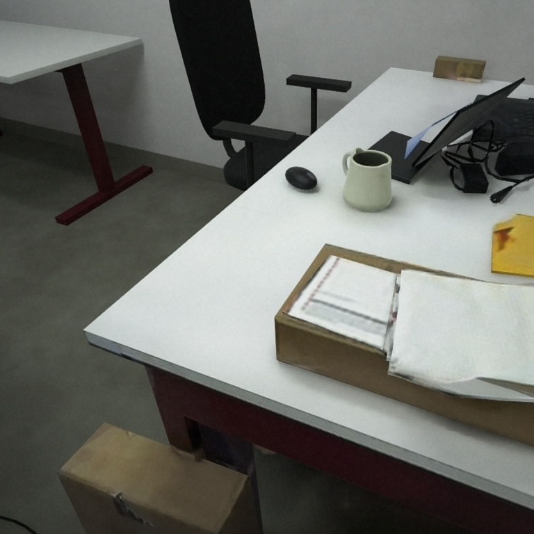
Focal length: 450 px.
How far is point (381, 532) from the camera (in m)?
1.15
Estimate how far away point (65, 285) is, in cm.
190.0
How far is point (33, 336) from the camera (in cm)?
167.1
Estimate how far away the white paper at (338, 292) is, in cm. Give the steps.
Real size: about 11.8 cm
Edge pixels: (307, 281), (389, 312)
Size in pixels = sqrt((389 - 307)^2 + (312 - 281)^2) = 88 px
Distance = focal length * real size / size in pixels = 450 * 11.8 / 88 = 60.3 cm
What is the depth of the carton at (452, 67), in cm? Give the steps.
Real size: about 17.3 cm
Edge pixels: (434, 65), (483, 72)
Size in pixels = sqrt((483 - 434)^2 + (72 - 65)^2) = 49 px
Distance = focal length * real size / size in pixels = 450 * 17.3 / 49 = 158.9 cm
